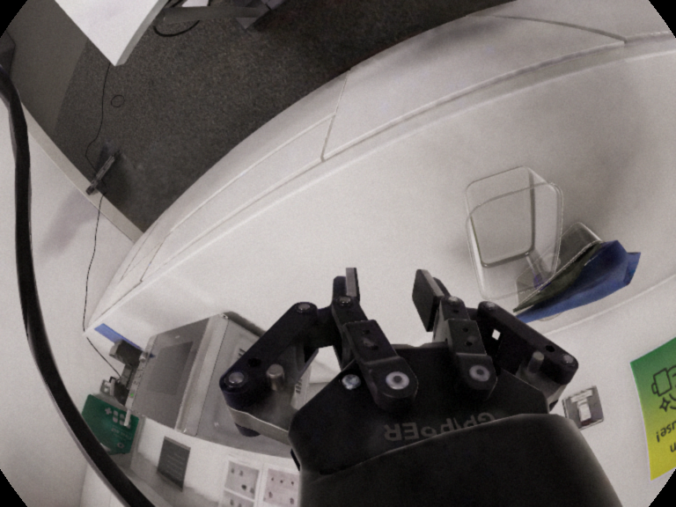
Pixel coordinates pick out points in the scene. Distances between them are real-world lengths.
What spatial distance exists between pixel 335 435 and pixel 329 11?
115.3 cm

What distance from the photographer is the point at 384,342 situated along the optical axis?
8.8 centimetres

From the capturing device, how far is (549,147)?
0.706ft

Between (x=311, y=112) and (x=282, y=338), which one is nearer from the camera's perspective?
(x=282, y=338)

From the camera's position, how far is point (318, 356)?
2.115 ft

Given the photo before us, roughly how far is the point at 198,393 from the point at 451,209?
0.47m

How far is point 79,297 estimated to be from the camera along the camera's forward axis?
1167mm

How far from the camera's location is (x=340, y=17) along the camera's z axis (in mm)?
754

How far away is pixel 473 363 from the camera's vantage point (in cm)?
7.3

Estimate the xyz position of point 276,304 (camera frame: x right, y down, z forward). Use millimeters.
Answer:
(-109, 91, 477)

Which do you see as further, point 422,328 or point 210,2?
point 210,2

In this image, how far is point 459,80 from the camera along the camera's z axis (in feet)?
0.87

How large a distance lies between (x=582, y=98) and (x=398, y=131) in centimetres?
20.5

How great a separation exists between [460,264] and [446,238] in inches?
2.34

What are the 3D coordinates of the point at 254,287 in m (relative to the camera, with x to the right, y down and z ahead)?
(-0.138, 0.056, 0.442)

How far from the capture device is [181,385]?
1.358 ft

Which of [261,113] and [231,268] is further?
[261,113]
